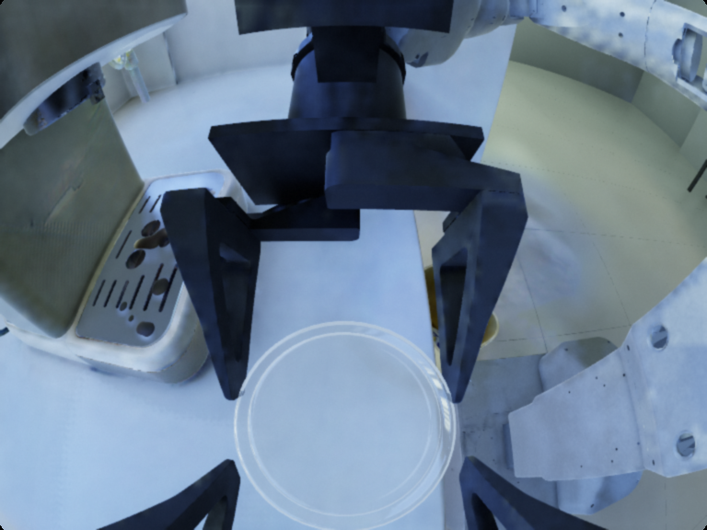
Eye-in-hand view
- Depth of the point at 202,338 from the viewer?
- 17.9 cm
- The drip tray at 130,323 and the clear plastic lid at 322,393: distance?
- 14.4 cm
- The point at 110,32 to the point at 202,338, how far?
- 18.2 cm
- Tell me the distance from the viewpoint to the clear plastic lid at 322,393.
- 10.5 cm
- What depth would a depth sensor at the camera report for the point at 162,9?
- 9.8 cm
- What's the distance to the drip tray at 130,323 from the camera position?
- 15.7 cm
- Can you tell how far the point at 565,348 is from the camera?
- 63.9 cm
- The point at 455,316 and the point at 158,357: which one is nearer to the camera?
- the point at 455,316
